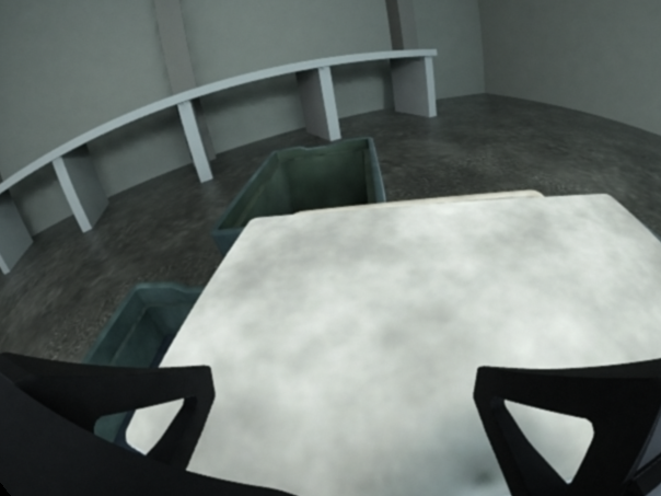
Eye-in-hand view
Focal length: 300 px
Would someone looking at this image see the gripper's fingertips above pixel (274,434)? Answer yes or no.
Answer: yes
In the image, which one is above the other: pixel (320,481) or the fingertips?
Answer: the fingertips
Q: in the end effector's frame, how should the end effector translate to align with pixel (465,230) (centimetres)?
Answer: right 13.7 centimeters and up 5.2 centimeters
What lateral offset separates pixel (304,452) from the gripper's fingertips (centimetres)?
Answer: left 2.4 centimeters
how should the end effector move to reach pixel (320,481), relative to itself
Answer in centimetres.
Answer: left 1.4 centimeters, down 8.9 centimeters and forward 3.2 centimeters
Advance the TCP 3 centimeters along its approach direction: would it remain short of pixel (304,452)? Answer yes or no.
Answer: yes
